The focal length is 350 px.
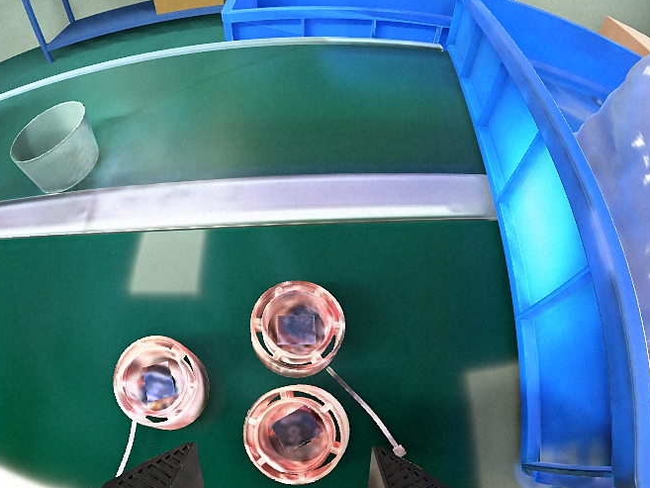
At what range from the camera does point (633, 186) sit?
0.154 metres

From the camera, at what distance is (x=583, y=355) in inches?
6.02

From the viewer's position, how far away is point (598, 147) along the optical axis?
18.3 centimetres

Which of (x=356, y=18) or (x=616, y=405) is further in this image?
(x=356, y=18)

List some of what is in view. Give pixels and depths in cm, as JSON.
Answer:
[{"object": "pink housing", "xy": [305, 332], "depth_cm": 20.5}, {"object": "round tub", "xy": [44, 144], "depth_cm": 29.1}, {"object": "blue crate", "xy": [552, 234], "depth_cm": 20.6}]

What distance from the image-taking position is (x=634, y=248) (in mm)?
154

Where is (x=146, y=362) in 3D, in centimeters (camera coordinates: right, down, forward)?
(-11.1, 7.5, 19.1)

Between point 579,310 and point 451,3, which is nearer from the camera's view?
point 579,310

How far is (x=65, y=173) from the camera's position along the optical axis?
10.57 inches

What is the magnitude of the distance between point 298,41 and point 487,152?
0.307 meters

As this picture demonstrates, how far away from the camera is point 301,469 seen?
0.156m

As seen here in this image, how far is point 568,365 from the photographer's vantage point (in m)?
0.165

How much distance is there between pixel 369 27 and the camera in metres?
0.468

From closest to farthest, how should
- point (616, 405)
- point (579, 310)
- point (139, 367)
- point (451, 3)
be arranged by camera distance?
1. point (616, 405)
2. point (579, 310)
3. point (139, 367)
4. point (451, 3)

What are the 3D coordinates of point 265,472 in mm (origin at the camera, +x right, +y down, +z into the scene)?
(-30, 122, 157)

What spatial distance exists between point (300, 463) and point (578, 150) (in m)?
0.250

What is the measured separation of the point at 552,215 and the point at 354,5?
80.8 centimetres

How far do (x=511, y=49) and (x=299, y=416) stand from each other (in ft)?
1.094
